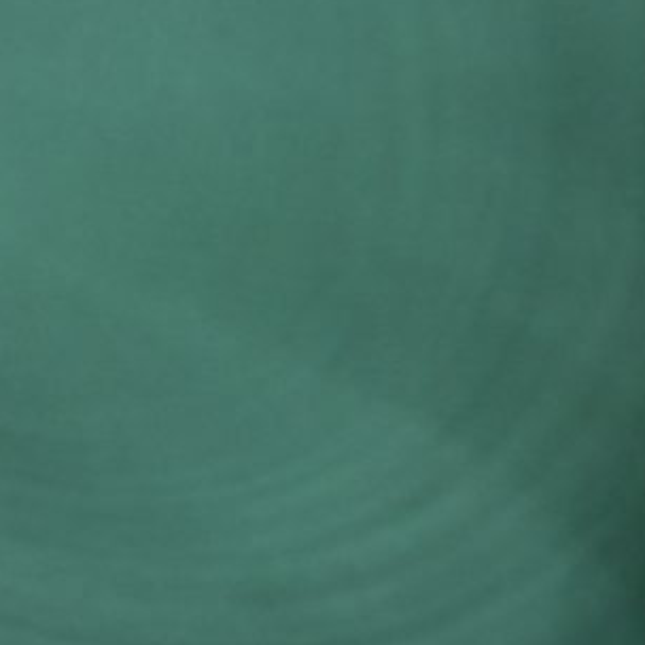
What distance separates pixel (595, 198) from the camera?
The camera sees pixel (595, 198) at a depth of 13.0 cm.
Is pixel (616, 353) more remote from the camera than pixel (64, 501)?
no
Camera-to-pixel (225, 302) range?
In this image, the depth of pixel (225, 302) is roughly 15.7 cm.
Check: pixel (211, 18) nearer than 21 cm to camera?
yes
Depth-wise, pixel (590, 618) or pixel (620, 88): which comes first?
Of pixel (620, 88) and pixel (590, 618), the one nearer the lens is pixel (620, 88).
